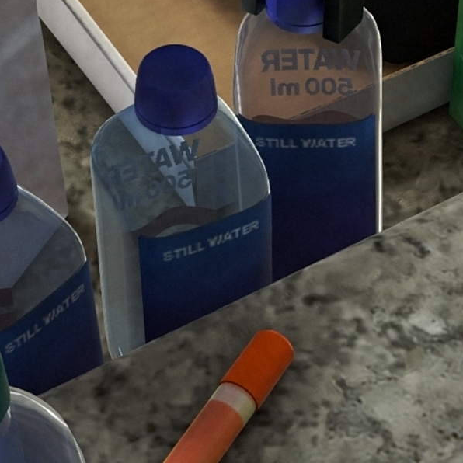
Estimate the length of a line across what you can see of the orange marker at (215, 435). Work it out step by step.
Real size ≈ 1.5 cm
Opposite edges: (194, 419), (229, 445)
Apparent size = sqrt((229 - 194)^2 + (445 - 419)^2) = 44 px
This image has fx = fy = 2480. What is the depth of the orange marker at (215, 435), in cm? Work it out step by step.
Depth = focal length * real size / apparent size = 2480 * 1.5 / 44 = 84.5 cm
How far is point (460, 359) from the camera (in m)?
0.912
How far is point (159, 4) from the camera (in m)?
1.203
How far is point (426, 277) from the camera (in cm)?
93.9
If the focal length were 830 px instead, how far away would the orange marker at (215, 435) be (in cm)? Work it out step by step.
Depth = focal length * real size / apparent size = 830 * 1.5 / 44 = 28.3 cm
